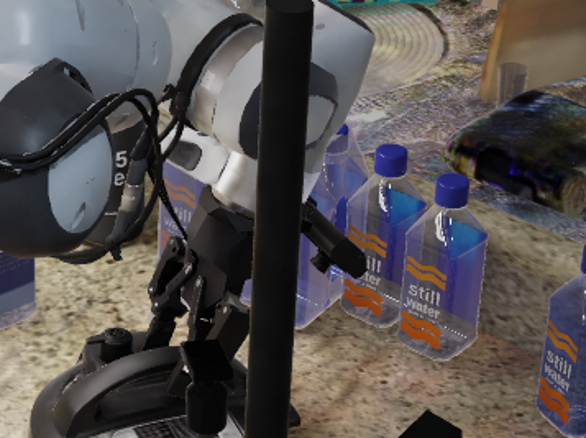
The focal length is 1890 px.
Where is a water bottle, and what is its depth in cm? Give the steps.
Pixel: (448, 299)
Opposite edges: (433, 359), (454, 174)
Span in the image = √((454 − 433)² + (359 − 174)²) = 186 px
True span ≈ 18.2 cm
Depth = focal length × true span / span in the image = 1890 × 18.2 / 186 = 184.9 cm
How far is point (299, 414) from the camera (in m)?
1.72
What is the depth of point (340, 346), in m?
1.82
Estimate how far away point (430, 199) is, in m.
1.83
